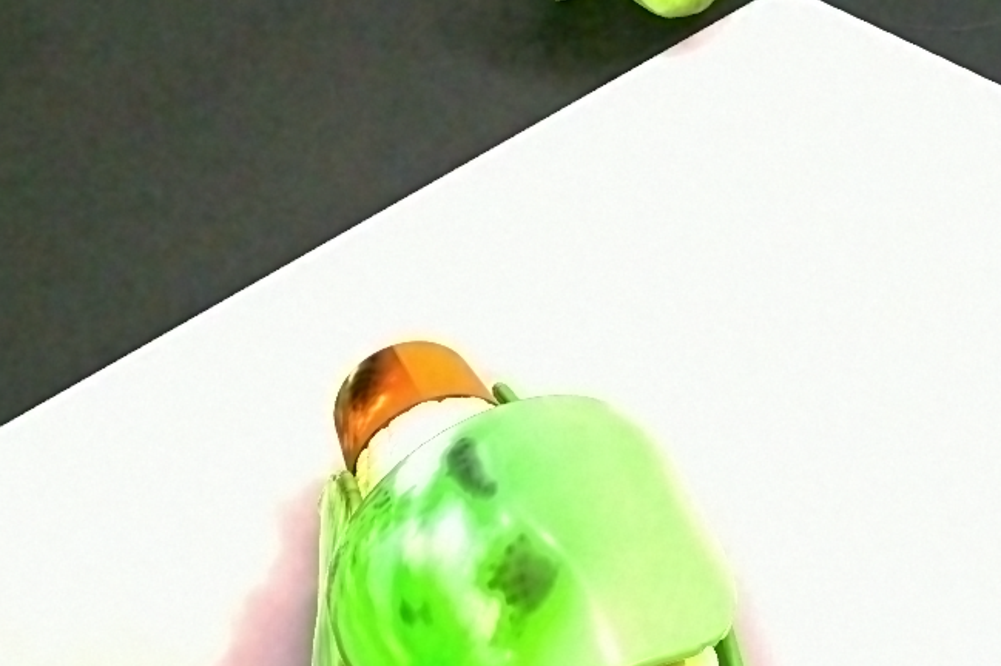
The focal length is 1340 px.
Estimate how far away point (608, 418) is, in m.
0.135
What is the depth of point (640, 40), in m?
0.262
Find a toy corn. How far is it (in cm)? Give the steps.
Position in the image: (502, 555)
Edge pixels: (338, 647), (692, 486)
Apparent size = √((692 − 338)² + (647 − 486)²) = 389 px
Real size ≈ 3.9 cm
Distance = focal length × real size / apparent size = 1340 × 3.9 / 389 = 13.4 cm
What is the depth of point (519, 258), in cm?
21.6
